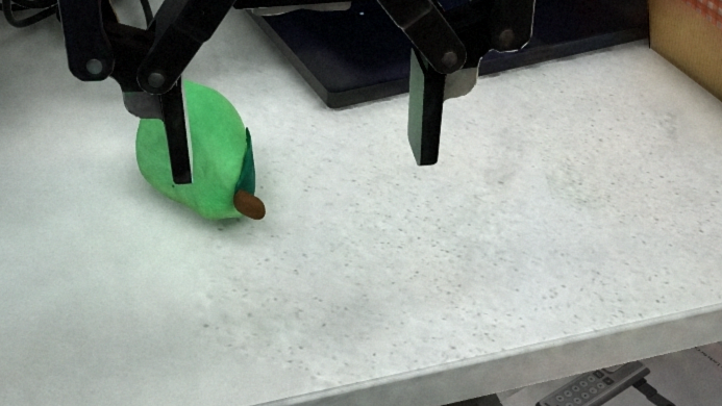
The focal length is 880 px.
Q1. Report the depth value at point <359, 196>. Tell me briefly.
A1. Point <359, 196> sits 0.523 m from the camera.

Q2. Distance between point <359, 196> and the black cable at <47, 2> please
Use a full sentence.
A2. The estimated distance from the black cable at <47, 2> to point <359, 196> is 0.308 m.

Q3. Not the pixel distance, the real one: how far is point <643, 71> from point <169, 122>? Use a full sentence.
A3. In the real scene, point <643, 71> and point <169, 122> are separated by 0.468 m, point to point.

Q4. How much distance lies between point <125, 193> and point <607, 4>, point to point? Use a full sentence.
A4. A string stretched from point <125, 193> to point <607, 4> would measure 0.416 m.

Q5. Estimate how far from the lens point <169, 122> is. Tell me briefly.
A5. The scene depth at point <169, 122> is 0.286 m.

Q6. does the black cable at <47, 2> exceed 0.5 m in distance from the camera
Yes or no?
A6. Yes

Q7. At what distance from the camera does point <607, 4> appear? Use a full sentence.
A7. In this image, the depth of point <607, 4> is roughly 0.710 m.

